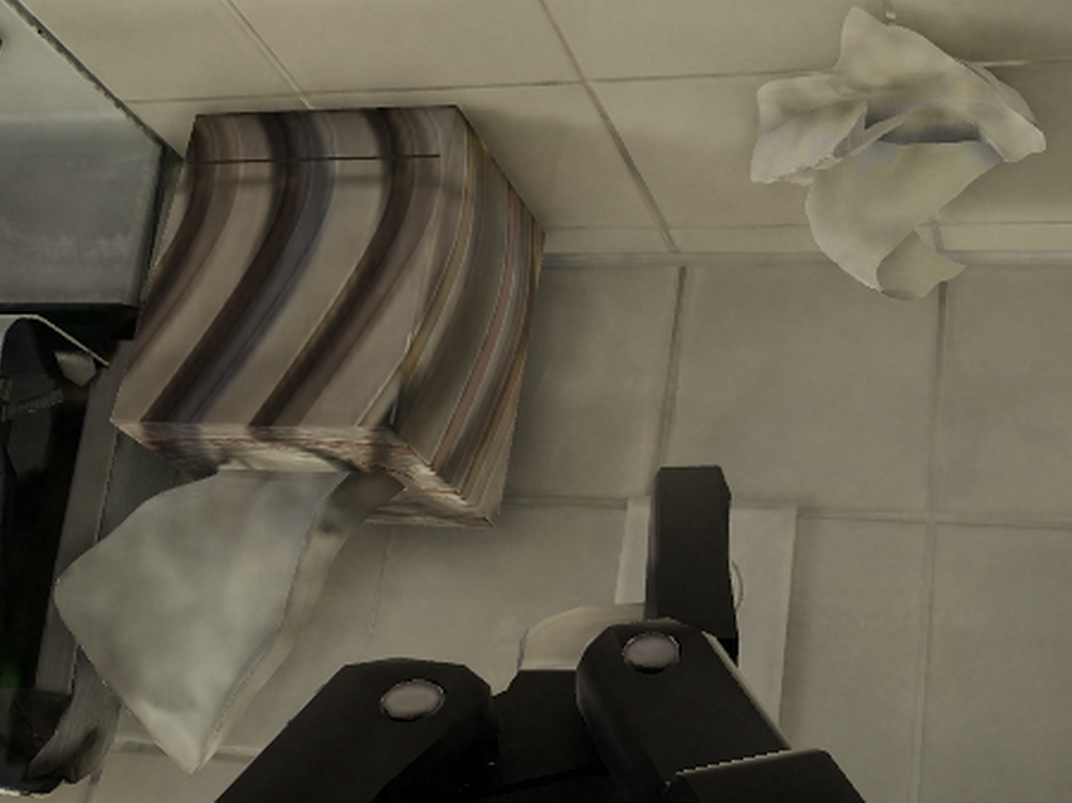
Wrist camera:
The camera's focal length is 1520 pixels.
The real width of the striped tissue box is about 0.147 metres.
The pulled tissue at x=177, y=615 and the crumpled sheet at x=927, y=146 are 0.320 metres apart.
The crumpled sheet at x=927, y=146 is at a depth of 0.526 metres.
